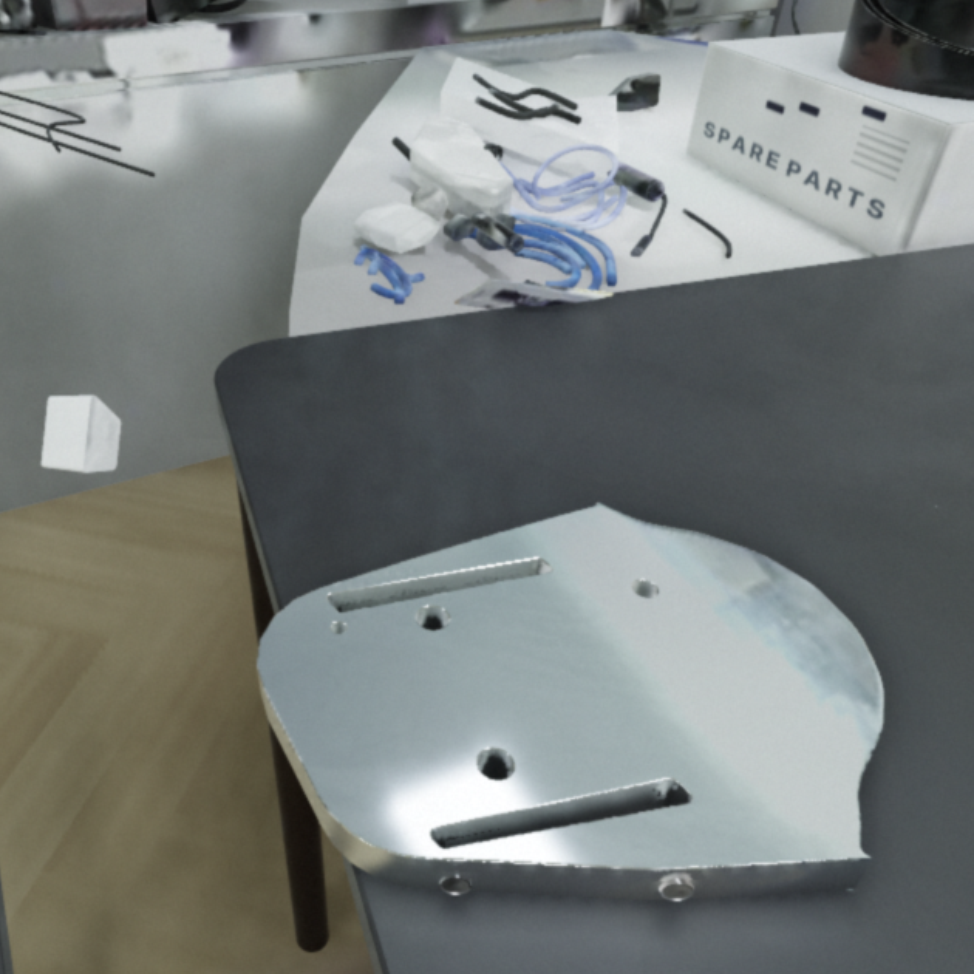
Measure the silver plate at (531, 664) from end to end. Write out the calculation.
Actual size ~ 22.4 cm
Endpoints: (262, 701), (882, 701)
Apparent size = 882 - 262 = 620 px
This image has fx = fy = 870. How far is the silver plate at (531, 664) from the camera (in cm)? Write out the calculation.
Distance = focal length * actual size / apparent size = 870 * 22.4 / 620 = 31.4 cm
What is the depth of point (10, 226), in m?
1.368
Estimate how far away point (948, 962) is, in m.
0.262
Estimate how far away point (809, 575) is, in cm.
39.6
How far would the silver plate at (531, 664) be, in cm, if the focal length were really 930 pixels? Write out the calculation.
Distance = focal length * actual size / apparent size = 930 * 22.4 / 620 = 33.6 cm
